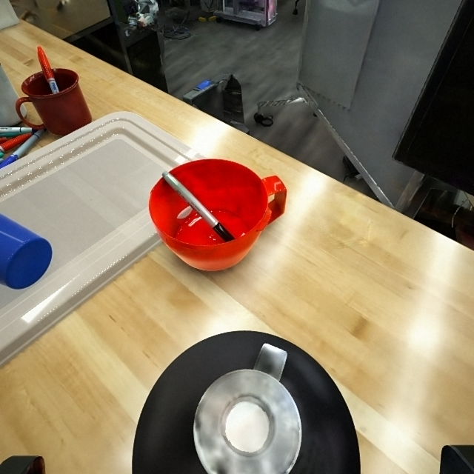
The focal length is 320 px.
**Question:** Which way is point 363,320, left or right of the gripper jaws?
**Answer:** right

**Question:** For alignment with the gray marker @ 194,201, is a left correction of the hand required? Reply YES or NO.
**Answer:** YES

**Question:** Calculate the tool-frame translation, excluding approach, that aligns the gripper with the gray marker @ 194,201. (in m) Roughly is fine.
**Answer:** 0.05 m left and 0.05 m up

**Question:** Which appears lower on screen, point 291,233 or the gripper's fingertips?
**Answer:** the gripper's fingertips

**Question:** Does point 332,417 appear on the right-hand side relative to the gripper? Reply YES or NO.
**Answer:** YES

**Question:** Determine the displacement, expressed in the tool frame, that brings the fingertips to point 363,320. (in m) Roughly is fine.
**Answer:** 0.14 m right, 0.08 m down and 0.27 m forward

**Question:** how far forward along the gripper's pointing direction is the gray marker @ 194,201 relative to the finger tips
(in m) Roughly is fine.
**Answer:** 0.32 m

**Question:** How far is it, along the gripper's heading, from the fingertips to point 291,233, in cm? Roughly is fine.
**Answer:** 36 cm

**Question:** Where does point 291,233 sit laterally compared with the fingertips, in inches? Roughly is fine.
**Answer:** 3 in right

